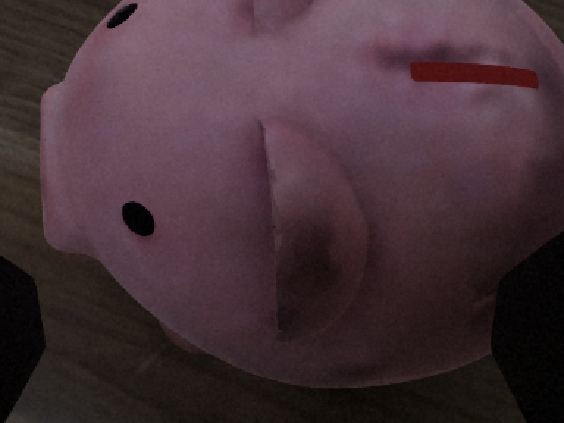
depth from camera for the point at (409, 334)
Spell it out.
fifteen centimetres

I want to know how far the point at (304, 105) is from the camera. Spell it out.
thirteen centimetres

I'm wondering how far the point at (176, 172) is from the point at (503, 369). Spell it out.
seven centimetres

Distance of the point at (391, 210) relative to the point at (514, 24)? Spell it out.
five centimetres

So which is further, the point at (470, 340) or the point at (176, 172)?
the point at (470, 340)

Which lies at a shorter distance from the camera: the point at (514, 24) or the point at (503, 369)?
the point at (503, 369)

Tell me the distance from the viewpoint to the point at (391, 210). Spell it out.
thirteen centimetres

